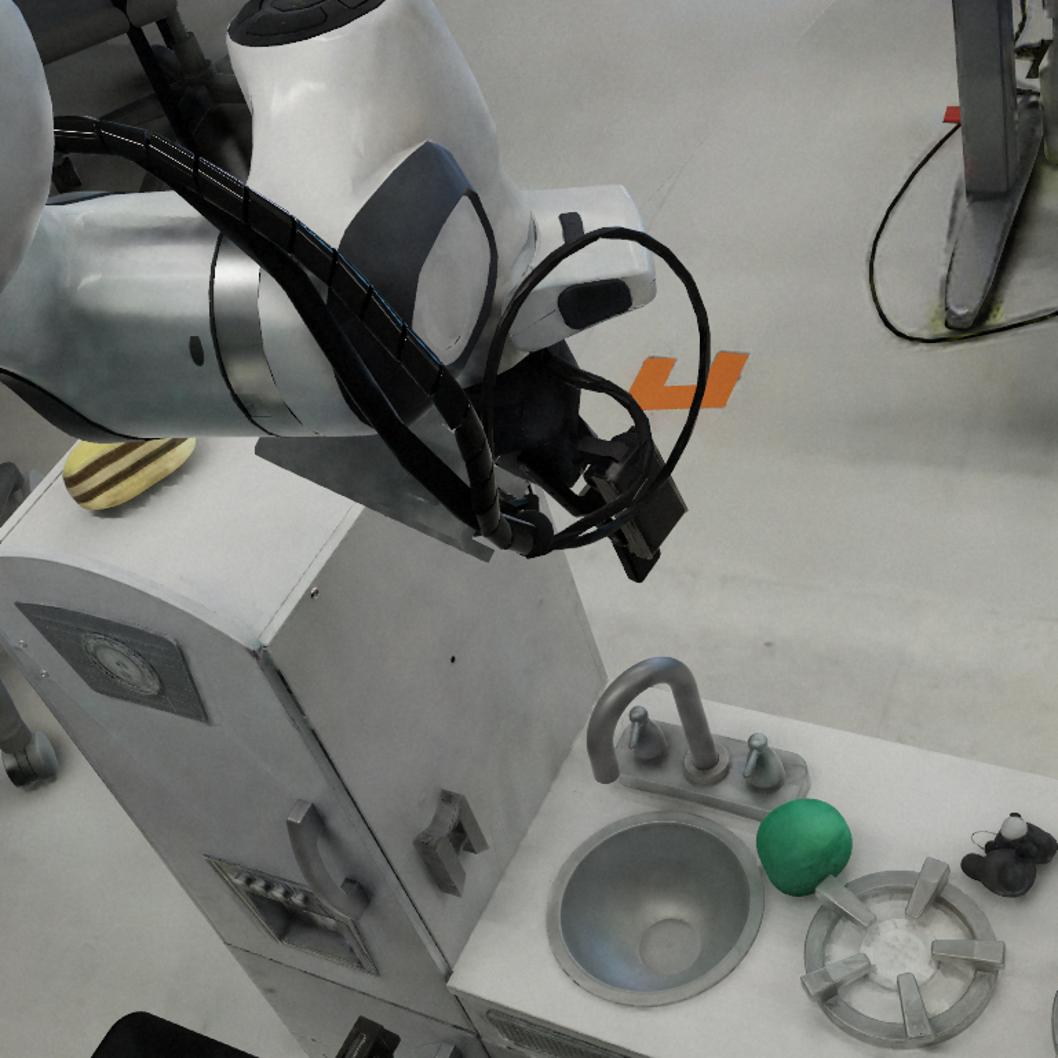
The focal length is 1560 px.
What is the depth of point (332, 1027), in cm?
138.4
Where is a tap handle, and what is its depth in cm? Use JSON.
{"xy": [773, 776], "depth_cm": 118.1}
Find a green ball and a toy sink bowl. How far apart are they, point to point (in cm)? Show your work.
Green ball: at (784, 845), depth: about 111.1 cm
Toy sink bowl: at (641, 940), depth: about 121.7 cm
Offset in the image plane: about 13.4 cm
Depth offset = 121.7 - 111.1 = 10.6 cm
Total distance = sqrt(offset in the image plane^2 + depth offset^2) = sqrt(13.4^2 + 10.6^2) = 17.1 cm
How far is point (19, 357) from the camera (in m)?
0.56
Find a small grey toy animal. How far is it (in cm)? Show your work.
Position in the image: (1027, 839)
Opposite edges: (985, 888), (1029, 821)
Apparent span = sqrt((1029 - 985)^2 + (888 - 821)^2) = 80 px
Physical span: about 5.7 cm
Depth = focal length * physical span / apparent span = 1560 * 5.7 / 80 = 111.2 cm
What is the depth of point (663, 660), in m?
1.13
